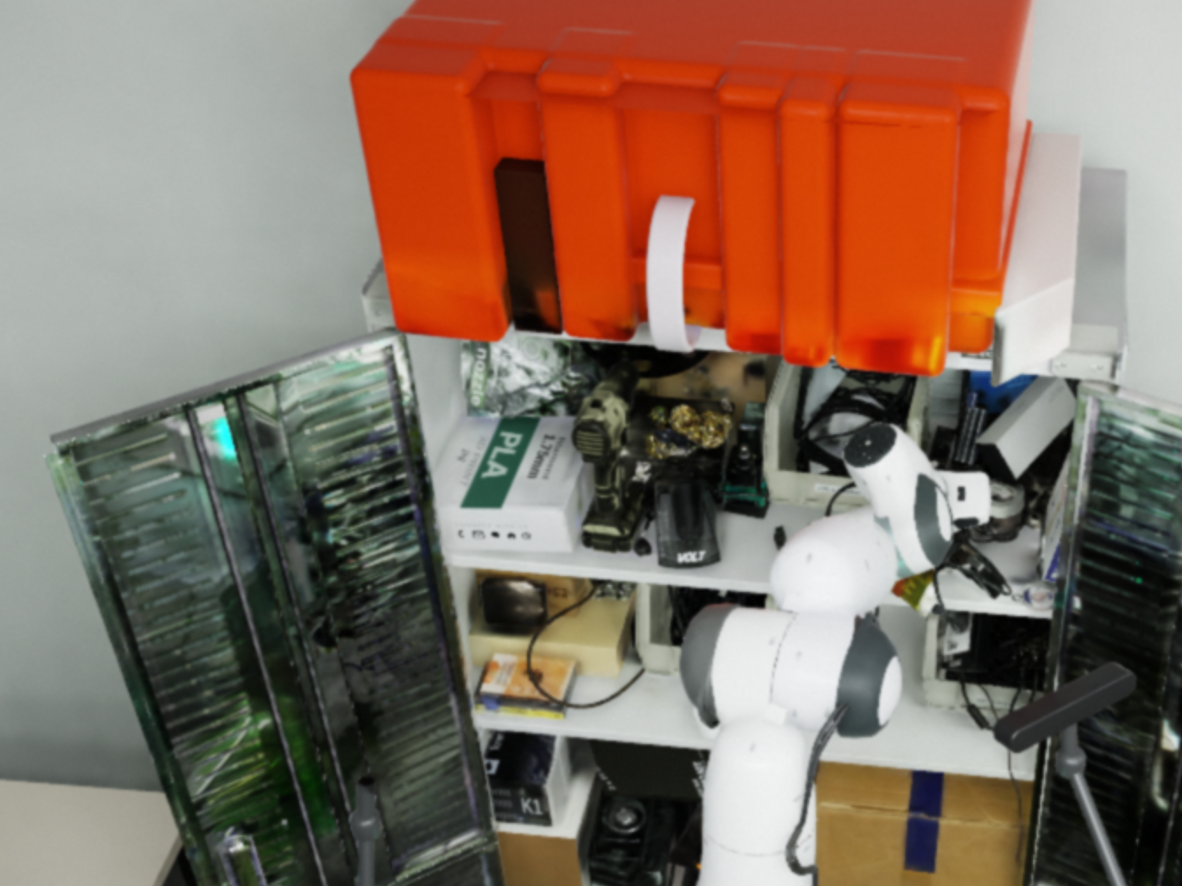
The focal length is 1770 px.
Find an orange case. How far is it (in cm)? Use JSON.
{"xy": [620, 133], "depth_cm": 189.0}
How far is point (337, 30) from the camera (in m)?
2.46
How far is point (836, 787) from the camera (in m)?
2.69
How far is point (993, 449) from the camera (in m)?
2.41
